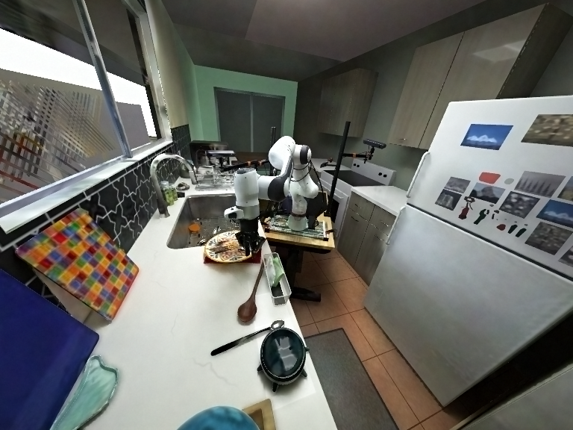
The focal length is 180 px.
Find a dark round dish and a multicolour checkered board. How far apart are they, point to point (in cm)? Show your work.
Dark round dish: at (282, 357), depth ≈ 49.0 cm
Multicolour checkered board: at (89, 269), depth ≈ 53.7 cm
Difference in the image plane ≈ 62.9 cm
Depth difference = 53.7 - 49.0 = 4.7 cm
Total distance = √(difference in the image plane² + depth difference²) = √(62.9² + 4.7²) = 63.1 cm
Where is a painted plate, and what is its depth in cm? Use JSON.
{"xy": [233, 257], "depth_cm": 82.5}
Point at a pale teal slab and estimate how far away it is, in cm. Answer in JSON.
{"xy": [86, 405], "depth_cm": 39.4}
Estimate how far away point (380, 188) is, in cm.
206.0
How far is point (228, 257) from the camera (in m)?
0.817
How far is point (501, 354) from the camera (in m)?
0.836
